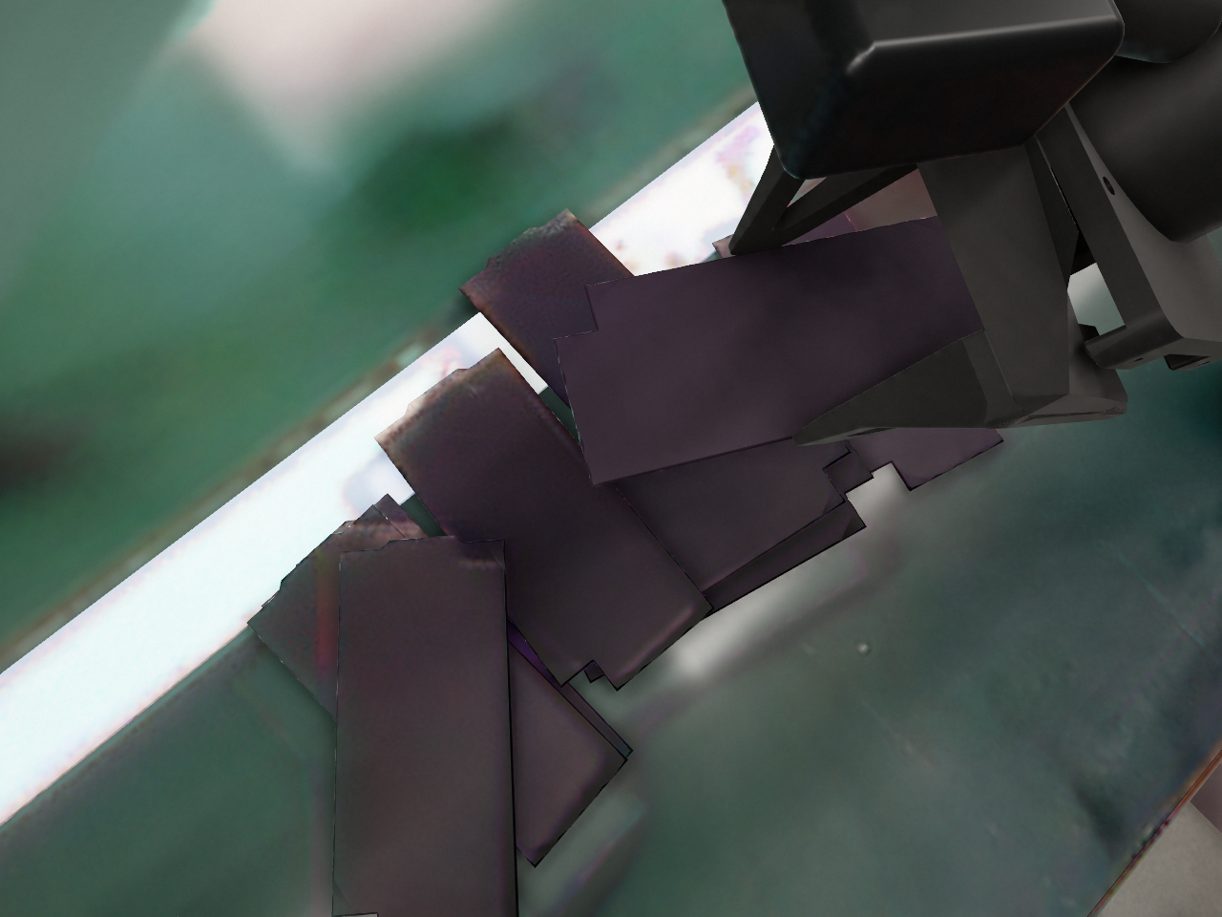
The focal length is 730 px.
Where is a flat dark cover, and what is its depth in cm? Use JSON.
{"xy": [504, 453], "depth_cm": 29.6}
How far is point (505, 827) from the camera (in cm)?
25.6
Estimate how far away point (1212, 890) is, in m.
0.724
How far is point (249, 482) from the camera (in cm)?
30.5
